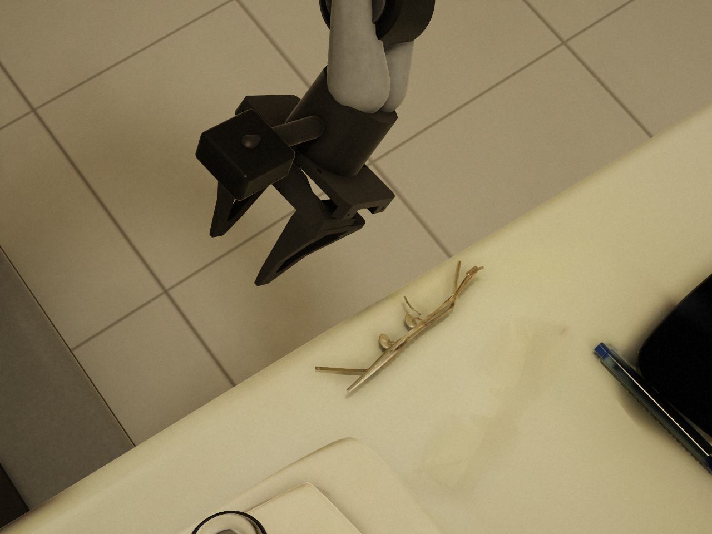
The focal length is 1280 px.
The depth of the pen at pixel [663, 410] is 0.85 meters.
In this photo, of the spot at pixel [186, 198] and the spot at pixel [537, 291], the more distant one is the spot at pixel [186, 198].
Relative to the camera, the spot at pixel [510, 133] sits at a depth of 1.90 meters.
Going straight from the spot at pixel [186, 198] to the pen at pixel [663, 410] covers 1.09 meters.
